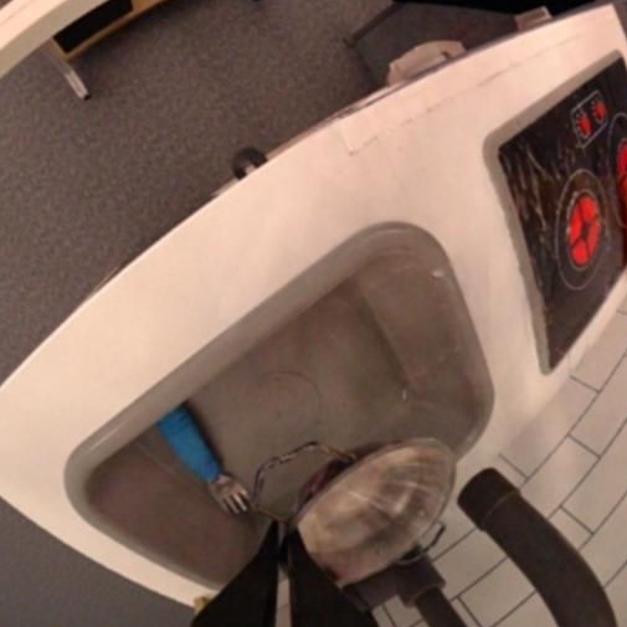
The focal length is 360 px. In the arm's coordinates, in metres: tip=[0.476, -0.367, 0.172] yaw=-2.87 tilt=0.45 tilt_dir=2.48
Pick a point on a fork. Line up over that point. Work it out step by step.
Fork: at (189, 435)
Where the gripper would land: (243, 411)
Error right in the image ≈ -0.038 m
Error up in the image ≈ -0.004 m
Image right, in the arm's axes = (cos(yaw), sin(yaw)) = (cos(-2.87), sin(-2.87)) = (-0.963, -0.268)
Image up, in the arm's axes = (-sin(yaw), cos(yaw)) = (0.268, -0.963)
Move = error right · image right + error up · image up = -0.038 · (-0.963, -0.268) + (-0.004) · (0.268, -0.963) = (0.036, 0.014) m
Target = tip + move = (0.476, -0.367) + (0.036, 0.014) = (0.512, -0.353) m
Distance to move = √(0.036² + 0.014²) = 0.039 m
Lined up to begin with (within 0.02 m)? 0.039 ≥ 0.02, so no
